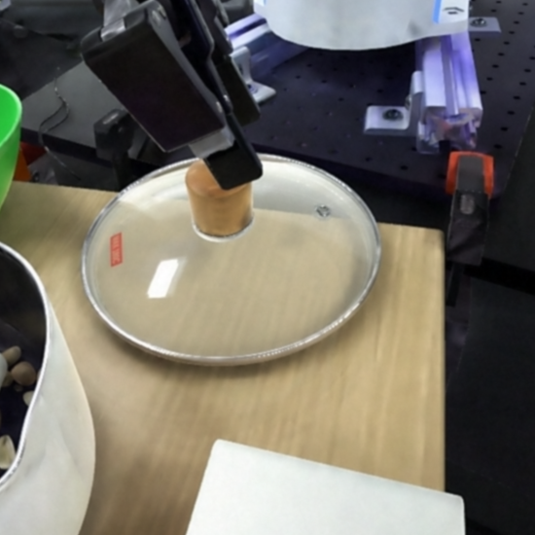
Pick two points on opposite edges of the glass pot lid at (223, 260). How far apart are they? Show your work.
Physical span ≈ 16.5 cm
Opposite edges: (80, 271), (381, 248)
Span in pixels = √((381 - 80)² + (271 - 248)²) = 302 px
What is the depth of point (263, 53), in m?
0.555
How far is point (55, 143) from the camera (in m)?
0.534
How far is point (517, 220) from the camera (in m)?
0.373
